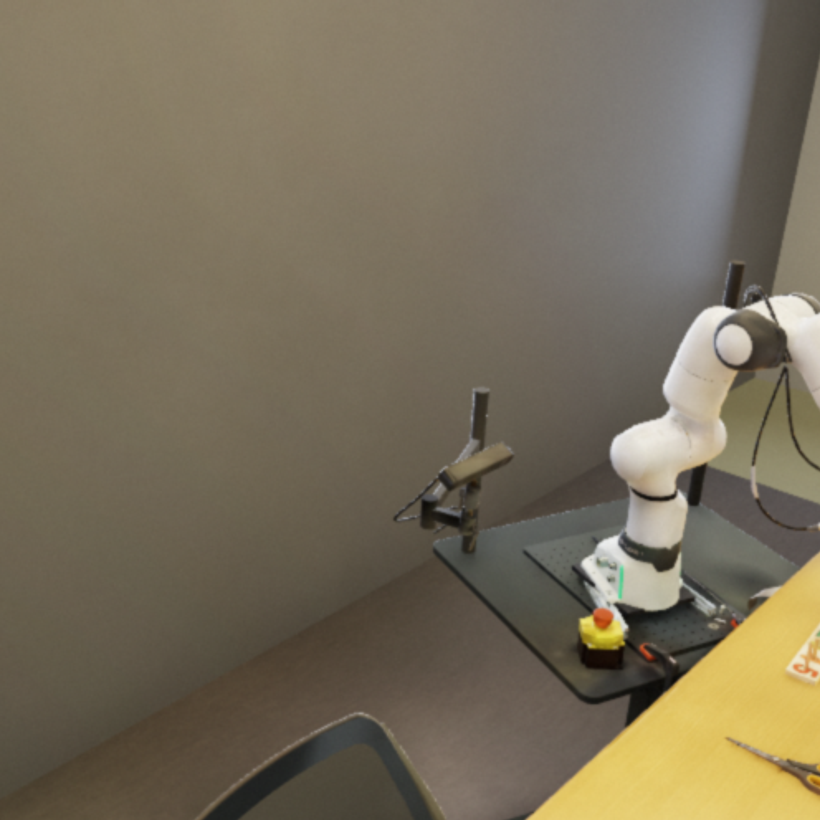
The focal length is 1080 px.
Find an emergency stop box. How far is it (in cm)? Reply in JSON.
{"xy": [594, 634], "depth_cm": 205.3}
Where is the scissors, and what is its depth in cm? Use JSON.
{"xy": [797, 769], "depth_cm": 168.2}
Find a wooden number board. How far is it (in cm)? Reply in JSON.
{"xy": [814, 658], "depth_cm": 194.1}
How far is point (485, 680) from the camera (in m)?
3.52
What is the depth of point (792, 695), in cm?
186.5
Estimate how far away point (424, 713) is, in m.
3.36
